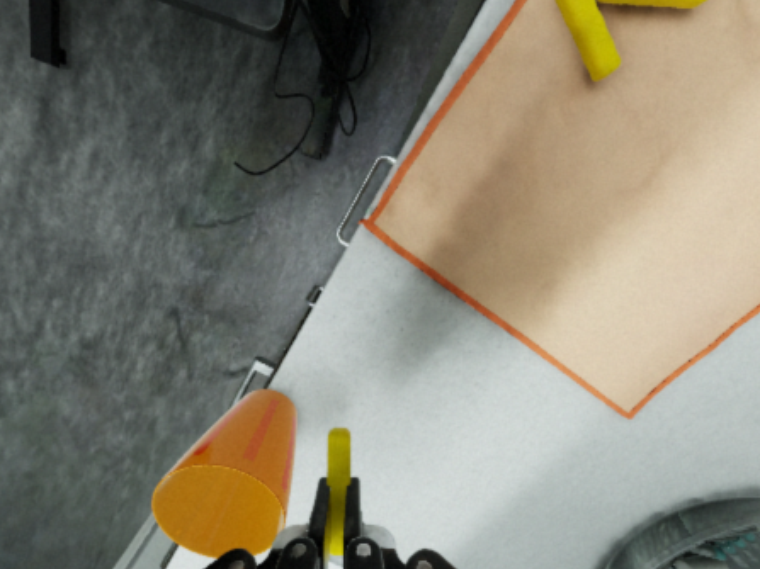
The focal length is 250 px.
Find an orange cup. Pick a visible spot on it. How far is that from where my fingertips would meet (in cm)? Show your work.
Where the fingertips would meet: at (339, 498), depth ≈ 12.5 cm
Orange cup: at (211, 488), depth ≈ 18.4 cm
Ahead = object depth − fingertip depth = 18.4 − 12.5 = 5.9 cm
Right of the fingertips ≈ -9.7 cm
Down from the fingertips ≈ 4.2 cm
Total distance = √(ahead² + right² + down²) = √(5.9² + (-9.7)² + 4.2²) = 12.1 cm
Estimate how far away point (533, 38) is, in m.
0.14
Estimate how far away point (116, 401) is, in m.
1.31
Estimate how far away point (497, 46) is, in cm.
14.4
